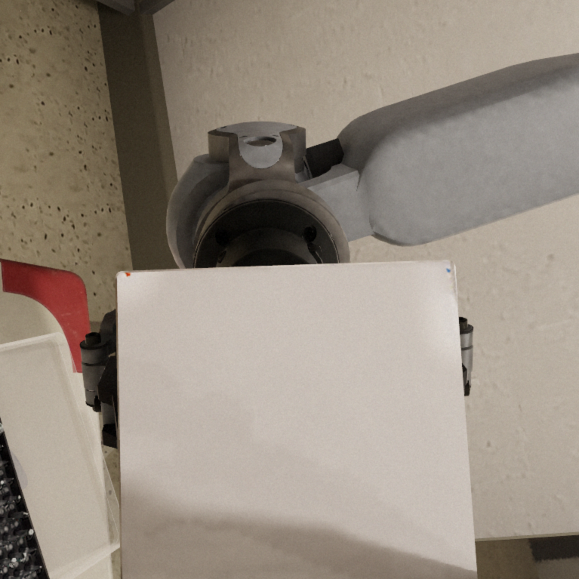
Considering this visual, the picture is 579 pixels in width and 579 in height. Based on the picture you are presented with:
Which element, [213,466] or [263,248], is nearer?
[213,466]

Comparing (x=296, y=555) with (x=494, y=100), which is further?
(x=494, y=100)

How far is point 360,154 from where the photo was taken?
18.84 inches

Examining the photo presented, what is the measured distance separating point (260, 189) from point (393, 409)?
20.4 centimetres

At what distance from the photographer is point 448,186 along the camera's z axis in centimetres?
47.8

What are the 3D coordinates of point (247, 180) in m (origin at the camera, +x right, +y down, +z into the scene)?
(-0.021, -0.055, 0.433)

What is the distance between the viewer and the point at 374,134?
0.479 m

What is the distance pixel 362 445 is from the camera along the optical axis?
8.61 inches

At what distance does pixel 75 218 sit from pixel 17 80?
304mm

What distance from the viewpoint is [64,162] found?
1777 millimetres

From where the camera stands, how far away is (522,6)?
1.416m

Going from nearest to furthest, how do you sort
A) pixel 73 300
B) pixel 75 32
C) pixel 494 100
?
pixel 494 100 → pixel 73 300 → pixel 75 32

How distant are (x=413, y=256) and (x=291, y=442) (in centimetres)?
129.2

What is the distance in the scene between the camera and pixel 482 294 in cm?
140.8

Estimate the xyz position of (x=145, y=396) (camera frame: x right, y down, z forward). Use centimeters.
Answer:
(-3.7, 2.7, 21.8)

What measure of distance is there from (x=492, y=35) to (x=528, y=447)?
2.221 feet

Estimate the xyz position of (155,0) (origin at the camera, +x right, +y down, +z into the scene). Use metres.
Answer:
(-0.301, -0.648, 1.906)

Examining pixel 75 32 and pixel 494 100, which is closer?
pixel 494 100

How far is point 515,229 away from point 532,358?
0.208 metres

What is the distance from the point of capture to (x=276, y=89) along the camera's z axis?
1.704 metres

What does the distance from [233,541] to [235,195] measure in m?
0.224

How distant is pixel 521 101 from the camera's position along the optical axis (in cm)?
47.2

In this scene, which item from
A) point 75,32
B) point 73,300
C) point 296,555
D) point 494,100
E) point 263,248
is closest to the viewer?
point 296,555
